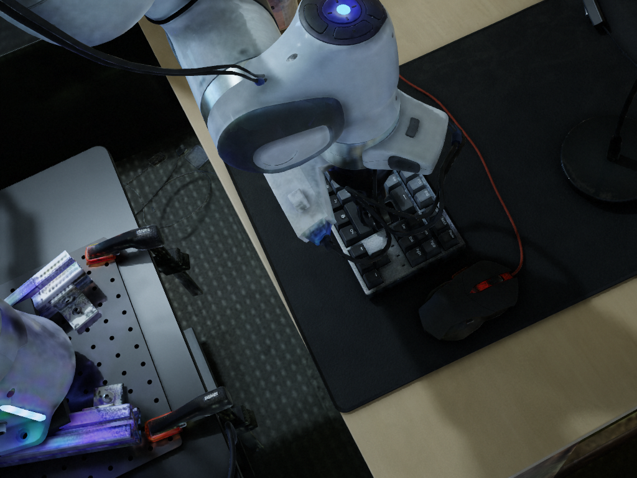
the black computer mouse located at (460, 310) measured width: 6.4 centimeters
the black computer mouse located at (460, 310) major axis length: 12.1 centimeters
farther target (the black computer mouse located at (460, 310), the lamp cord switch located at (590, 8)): the lamp cord switch
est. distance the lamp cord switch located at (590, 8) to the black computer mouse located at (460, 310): 47.0 centimeters
